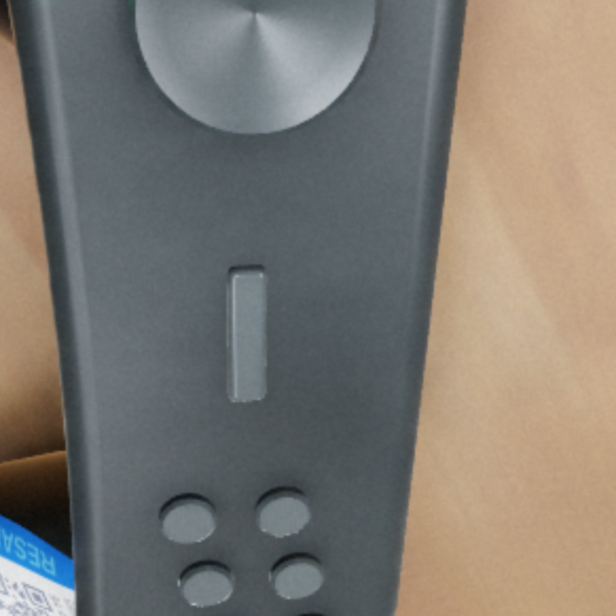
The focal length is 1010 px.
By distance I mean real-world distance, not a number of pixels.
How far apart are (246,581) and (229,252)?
56mm

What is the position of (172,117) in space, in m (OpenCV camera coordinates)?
(-0.016, -0.022, 0.117)

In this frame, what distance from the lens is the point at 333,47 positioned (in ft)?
0.38

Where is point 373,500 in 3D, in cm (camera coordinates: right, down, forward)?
(1.0, 2.9, 14.9)

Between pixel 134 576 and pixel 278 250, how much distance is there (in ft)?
0.19

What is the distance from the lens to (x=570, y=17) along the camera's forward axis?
15.9 centimetres

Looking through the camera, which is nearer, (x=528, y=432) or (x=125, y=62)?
(x=125, y=62)

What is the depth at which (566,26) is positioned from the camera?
6.30 inches

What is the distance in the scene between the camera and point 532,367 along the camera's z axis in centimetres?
18.9

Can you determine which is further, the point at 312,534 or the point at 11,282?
the point at 11,282

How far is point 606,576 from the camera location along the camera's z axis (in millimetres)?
215

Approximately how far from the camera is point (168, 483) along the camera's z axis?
141 millimetres

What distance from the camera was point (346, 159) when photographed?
12.3 cm

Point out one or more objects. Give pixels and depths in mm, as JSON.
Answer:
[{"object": "dark gray controller", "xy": [255, 172], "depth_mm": 122}]

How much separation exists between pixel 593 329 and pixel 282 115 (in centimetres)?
9.2

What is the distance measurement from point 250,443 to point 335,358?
17mm

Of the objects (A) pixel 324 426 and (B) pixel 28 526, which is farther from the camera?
(B) pixel 28 526

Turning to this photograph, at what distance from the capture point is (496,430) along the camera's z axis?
196mm
